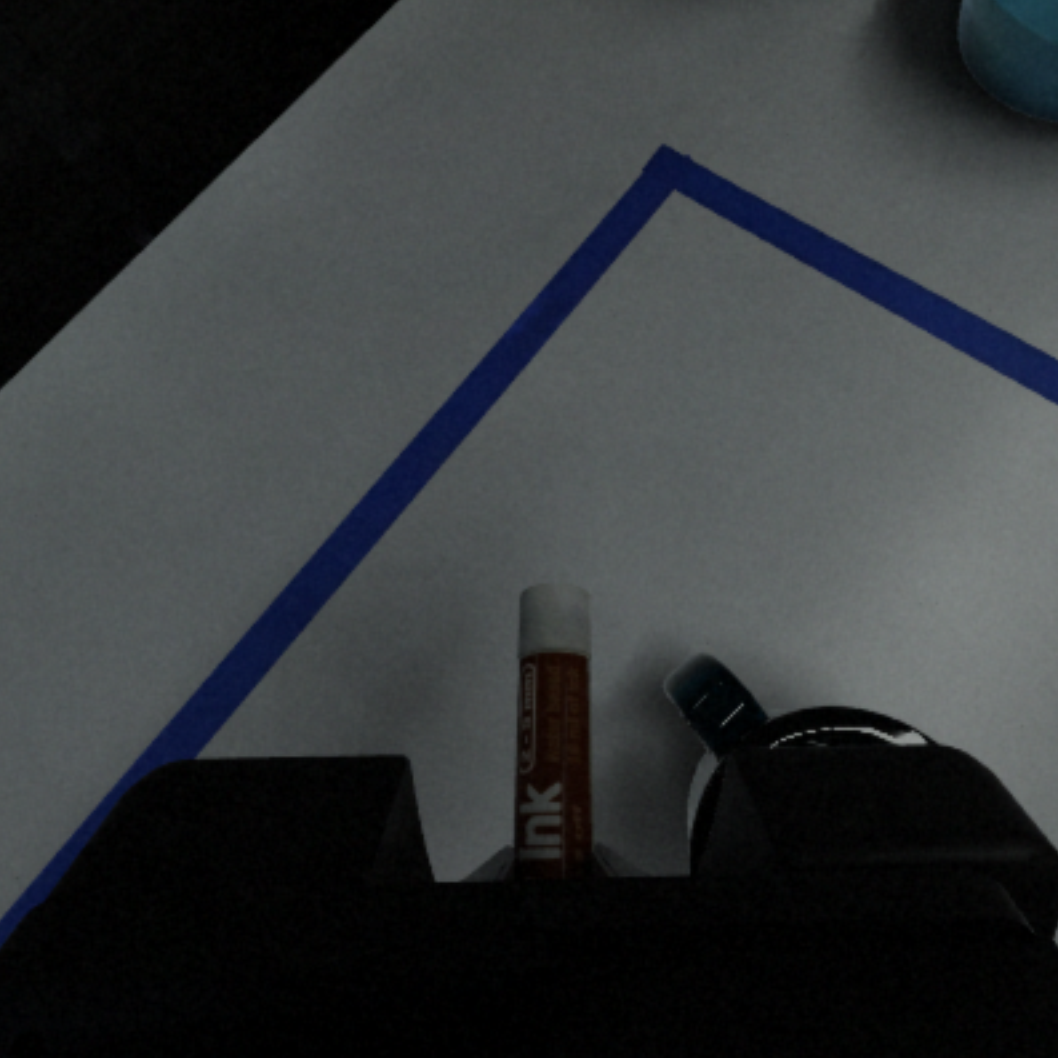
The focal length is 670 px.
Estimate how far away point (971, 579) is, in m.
0.33
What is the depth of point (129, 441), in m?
0.40
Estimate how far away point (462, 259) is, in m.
0.41
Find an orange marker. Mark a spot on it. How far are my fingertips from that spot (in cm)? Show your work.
Where the fingertips would meet: pixel (549, 862), depth ≈ 14.6 cm
Orange marker: pixel (560, 726), depth ≈ 14.5 cm
Ahead = object depth - fingertip depth = 14.5 - 14.6 = -0.1 cm
Right of the fingertips ≈ 0.2 cm
Down from the fingertips ≈ -3.0 cm
Distance = √(ahead² + right² + down²) = √((-0.1)² + 0.2² + (-3.0)²) = 3.0 cm
